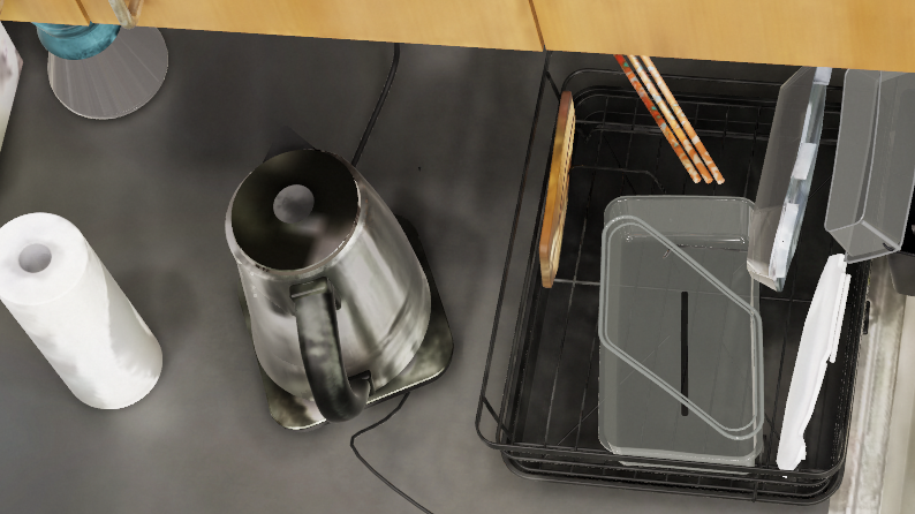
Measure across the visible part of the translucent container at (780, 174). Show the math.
Real span ≈ 4.6 cm
Opposite edges: (761, 170), (811, 181)
Span in the image = √((811 - 761)² + (181 - 170)²) = 51 px
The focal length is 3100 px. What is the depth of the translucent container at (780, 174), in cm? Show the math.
Depth = focal length · real span / span in the image = 3100 · 4.6 / 51 = 279.6 cm
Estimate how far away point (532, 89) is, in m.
2.834
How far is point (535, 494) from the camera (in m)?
2.663
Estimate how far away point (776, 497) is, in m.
2.579
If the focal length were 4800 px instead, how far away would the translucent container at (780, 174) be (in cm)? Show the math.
Depth = focal length · real span / span in the image = 4800 · 4.6 / 51 = 432.9 cm
